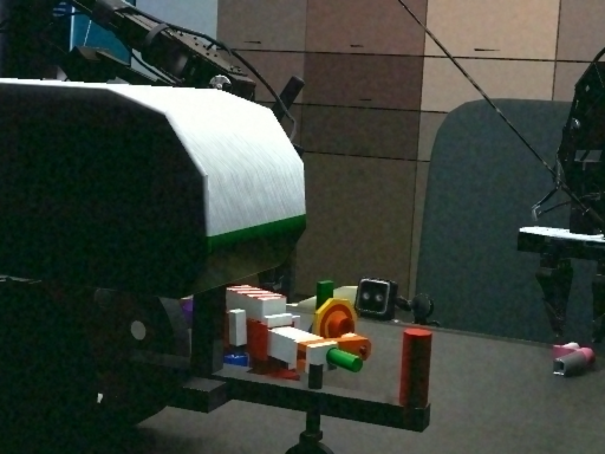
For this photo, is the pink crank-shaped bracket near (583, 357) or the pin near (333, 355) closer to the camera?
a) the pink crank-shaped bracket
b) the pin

b

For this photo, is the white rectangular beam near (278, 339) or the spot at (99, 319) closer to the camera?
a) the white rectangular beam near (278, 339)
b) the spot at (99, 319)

b

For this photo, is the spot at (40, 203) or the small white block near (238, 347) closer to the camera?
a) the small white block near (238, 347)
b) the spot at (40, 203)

b

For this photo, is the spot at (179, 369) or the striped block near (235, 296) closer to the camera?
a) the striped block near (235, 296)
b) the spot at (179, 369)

b

